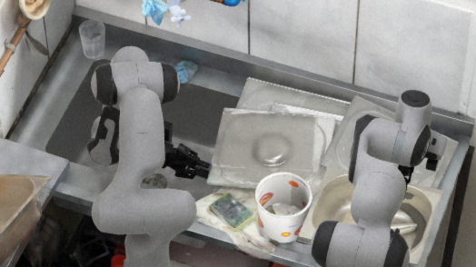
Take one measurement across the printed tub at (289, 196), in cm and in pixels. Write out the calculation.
True size ~ 18.8 cm
Opposite edges: (283, 172), (283, 242)
Size in the image = 242 - 172 = 70 px
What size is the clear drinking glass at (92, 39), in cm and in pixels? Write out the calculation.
True size ~ 11.6 cm
Opposite edges: (92, 19), (92, 59)
Size in the image = 59 - 19 = 40 px
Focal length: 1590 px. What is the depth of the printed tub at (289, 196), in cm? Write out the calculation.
Distance = focal length * true size / size in the image = 1590 * 18.8 / 70 = 427.0 cm
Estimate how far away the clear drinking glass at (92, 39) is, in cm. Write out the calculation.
Distance = focal length * true size / size in the image = 1590 * 11.6 / 40 = 461.1 cm
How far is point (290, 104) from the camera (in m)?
4.533
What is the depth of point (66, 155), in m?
4.654
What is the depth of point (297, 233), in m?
4.268
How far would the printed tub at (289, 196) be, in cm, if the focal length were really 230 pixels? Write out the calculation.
Distance = focal length * true size / size in the image = 230 * 18.8 / 70 = 61.8 cm
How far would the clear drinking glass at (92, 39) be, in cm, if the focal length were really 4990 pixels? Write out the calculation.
Distance = focal length * true size / size in the image = 4990 * 11.6 / 40 = 1447.1 cm
